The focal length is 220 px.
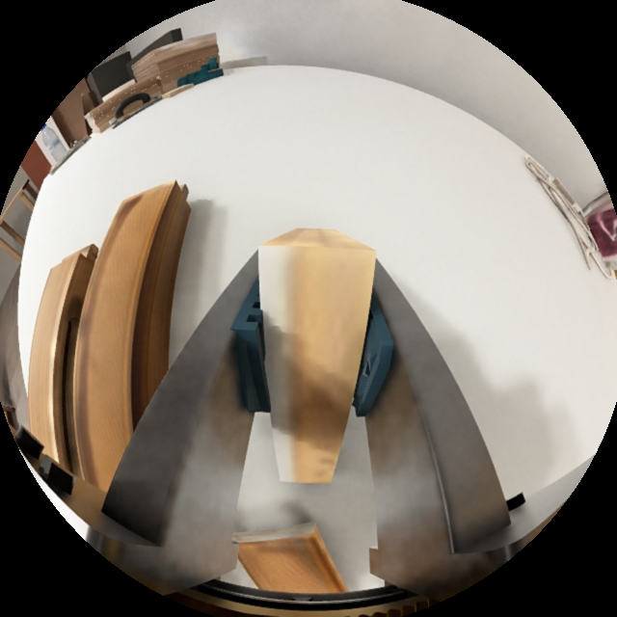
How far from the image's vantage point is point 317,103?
214 millimetres

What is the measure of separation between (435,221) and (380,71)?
0.785m

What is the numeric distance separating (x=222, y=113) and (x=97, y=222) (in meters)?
0.223

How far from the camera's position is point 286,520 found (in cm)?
6.5

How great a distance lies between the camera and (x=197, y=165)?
0.499ft

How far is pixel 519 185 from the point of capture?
6.67 inches

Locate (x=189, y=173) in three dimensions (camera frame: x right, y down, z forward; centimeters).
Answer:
(-10.3, -11.7, 14.8)

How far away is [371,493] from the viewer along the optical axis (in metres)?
0.070

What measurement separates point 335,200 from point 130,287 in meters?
0.125

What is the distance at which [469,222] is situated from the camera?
0.128 meters

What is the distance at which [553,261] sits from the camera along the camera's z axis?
4.80 inches

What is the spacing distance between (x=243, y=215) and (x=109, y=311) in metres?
0.093

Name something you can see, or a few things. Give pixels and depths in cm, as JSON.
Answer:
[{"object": "blue clamp", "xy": [221, 73], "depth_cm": 40.4}, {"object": "light wooden block", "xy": [296, 298], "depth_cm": 3.6}]

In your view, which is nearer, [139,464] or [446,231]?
[139,464]

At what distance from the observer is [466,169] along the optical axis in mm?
162

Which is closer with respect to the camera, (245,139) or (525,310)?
(525,310)

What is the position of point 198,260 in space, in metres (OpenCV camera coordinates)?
(-0.062, -0.027, 0.112)

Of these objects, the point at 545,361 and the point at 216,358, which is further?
the point at 545,361
